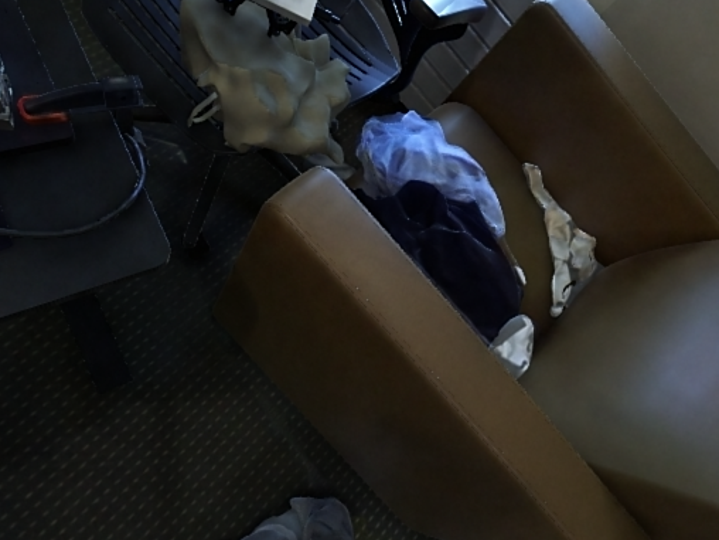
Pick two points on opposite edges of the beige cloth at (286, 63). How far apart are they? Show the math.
Physical size ≈ 28.2 cm
Edge pixels: (179, 50), (349, 71)
Size in pixels = √((349 − 179)² + (71 − 50)²) = 171 px
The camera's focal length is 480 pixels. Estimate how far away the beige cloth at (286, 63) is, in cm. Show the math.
Distance from the camera = focal length × physical size / size in pixels = 480 × 28.2 / 171 = 79.2 cm
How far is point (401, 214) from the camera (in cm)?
76.6
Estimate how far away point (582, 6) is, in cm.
87.8
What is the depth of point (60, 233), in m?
0.413
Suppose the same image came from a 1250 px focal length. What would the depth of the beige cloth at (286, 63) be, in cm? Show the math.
Distance from the camera = focal length × physical size / size in pixels = 1250 × 28.2 / 171 = 206.1 cm
